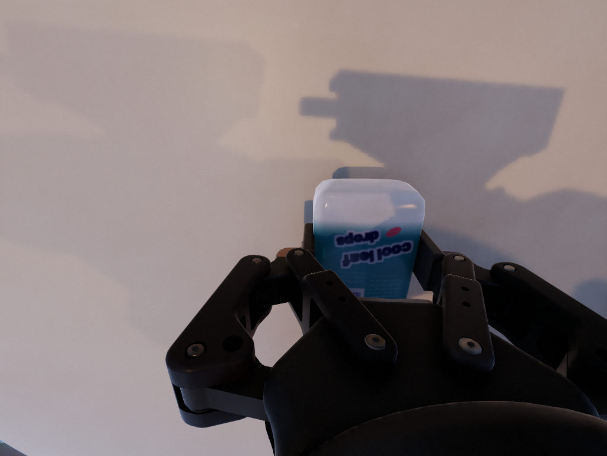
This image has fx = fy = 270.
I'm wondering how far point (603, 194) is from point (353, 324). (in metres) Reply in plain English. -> I get 0.264 metres.
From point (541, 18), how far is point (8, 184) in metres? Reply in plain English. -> Best guess: 0.404 metres.
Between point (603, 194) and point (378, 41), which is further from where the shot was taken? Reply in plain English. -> Point (603, 194) is further.
